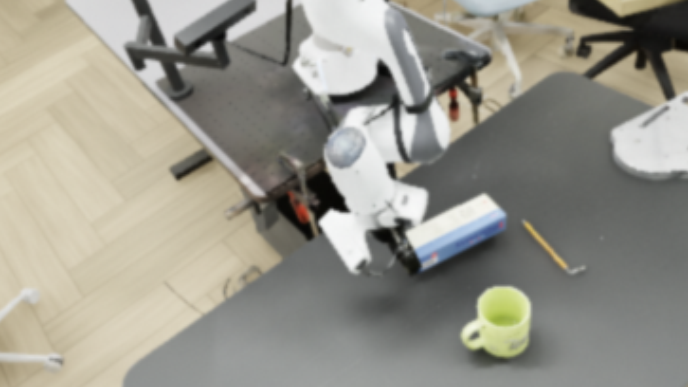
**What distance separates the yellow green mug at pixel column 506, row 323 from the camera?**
3.7 feet

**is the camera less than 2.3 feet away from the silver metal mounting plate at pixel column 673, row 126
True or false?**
false

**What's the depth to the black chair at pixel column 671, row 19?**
7.2 feet

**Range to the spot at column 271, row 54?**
5.5 feet

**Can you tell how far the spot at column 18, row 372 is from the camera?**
7.2 feet

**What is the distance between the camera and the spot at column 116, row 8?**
6.8 feet

